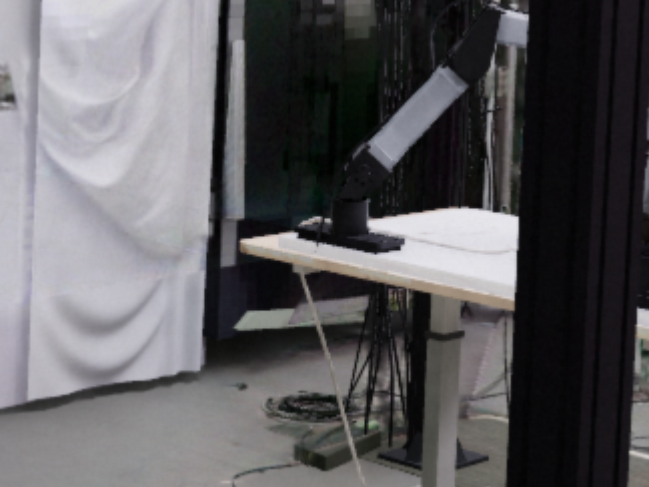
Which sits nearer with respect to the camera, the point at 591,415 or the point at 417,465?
the point at 591,415

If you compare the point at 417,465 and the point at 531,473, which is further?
the point at 417,465

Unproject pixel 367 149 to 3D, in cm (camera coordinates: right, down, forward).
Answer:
(7.1, -15.6, 361.8)

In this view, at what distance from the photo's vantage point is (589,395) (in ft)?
6.384

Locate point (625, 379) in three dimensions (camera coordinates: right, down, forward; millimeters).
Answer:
(275, 124, 1985)

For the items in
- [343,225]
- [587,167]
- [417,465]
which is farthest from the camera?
[417,465]

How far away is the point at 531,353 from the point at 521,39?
1669 mm

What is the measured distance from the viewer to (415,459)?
4.772 m

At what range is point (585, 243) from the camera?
1914mm

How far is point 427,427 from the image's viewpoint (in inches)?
158.95

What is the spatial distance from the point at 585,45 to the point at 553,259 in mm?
196

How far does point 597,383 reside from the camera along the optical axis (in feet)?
6.406

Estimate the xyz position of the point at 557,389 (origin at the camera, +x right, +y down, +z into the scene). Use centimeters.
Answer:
(20.9, 13.1, 195.4)

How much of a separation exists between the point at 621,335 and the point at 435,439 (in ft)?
6.794

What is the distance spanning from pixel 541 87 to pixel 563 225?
125 millimetres

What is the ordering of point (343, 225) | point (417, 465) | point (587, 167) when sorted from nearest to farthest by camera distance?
point (587, 167) < point (343, 225) < point (417, 465)

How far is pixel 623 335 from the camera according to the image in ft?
6.483

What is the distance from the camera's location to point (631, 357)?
1987 millimetres

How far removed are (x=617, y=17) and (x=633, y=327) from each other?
0.951ft

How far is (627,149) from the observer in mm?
1934

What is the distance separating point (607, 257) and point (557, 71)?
172 millimetres

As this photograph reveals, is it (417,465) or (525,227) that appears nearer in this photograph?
(525,227)

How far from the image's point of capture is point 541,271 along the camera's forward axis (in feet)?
6.402
